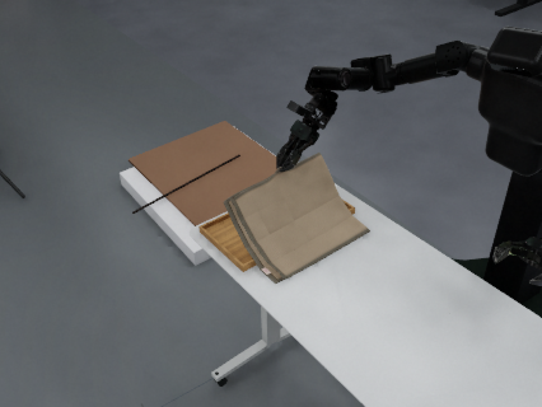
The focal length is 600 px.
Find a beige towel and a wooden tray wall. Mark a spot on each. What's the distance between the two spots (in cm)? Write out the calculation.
Beige towel: pixel (266, 215), depth ≈ 200.2 cm
Wooden tray wall: pixel (228, 253), depth ≈ 197.8 cm
Gap in the image plane ≈ 17.8 cm
Depth gap = 200.2 - 197.8 = 2.4 cm
Straight-line distance = sqrt(gap in the image plane^2 + depth gap^2) = sqrt(17.8^2 + 2.4^2) = 18.0 cm
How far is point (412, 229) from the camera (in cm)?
322.8
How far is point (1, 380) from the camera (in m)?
2.64
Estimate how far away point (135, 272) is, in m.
3.12
